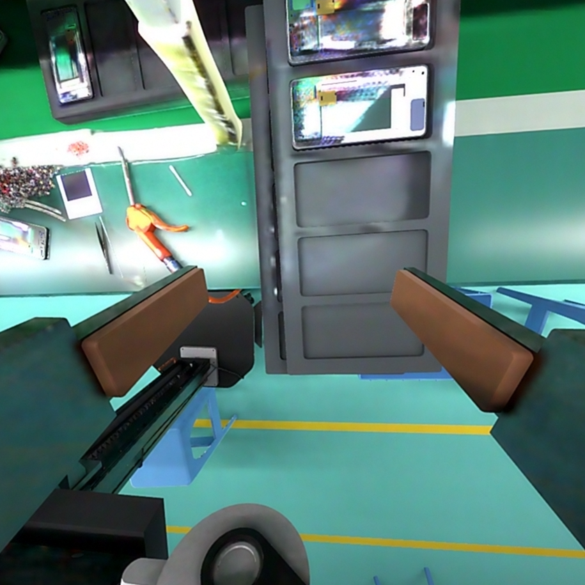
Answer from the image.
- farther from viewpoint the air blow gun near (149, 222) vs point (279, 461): Point (279, 461)
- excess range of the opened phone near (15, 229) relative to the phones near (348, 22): 0.235 m
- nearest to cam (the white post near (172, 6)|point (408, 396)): The white post near (172, 6)
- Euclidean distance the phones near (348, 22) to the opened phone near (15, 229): 0.783 m
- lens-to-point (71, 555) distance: 0.168 m
